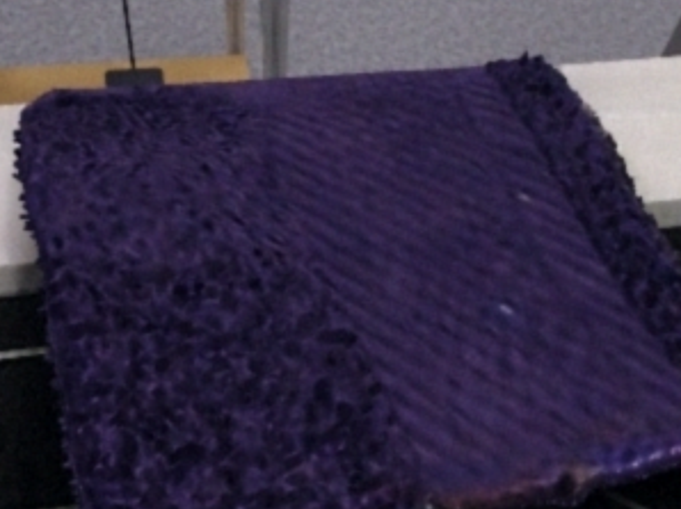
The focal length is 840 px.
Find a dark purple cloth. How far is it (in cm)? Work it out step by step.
Position in the image: (398, 350)
Endpoints: (55, 373), (657, 230)
Apparent size = sqrt((657 - 55)^2 + (373 - 230)^2) = 619 px
Actual size: about 10.3 cm
Distance = focal length * actual size / apparent size = 840 * 10.3 / 619 = 14.0 cm
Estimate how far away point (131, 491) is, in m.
0.11
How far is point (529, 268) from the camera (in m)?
0.14
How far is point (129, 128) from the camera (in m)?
0.15
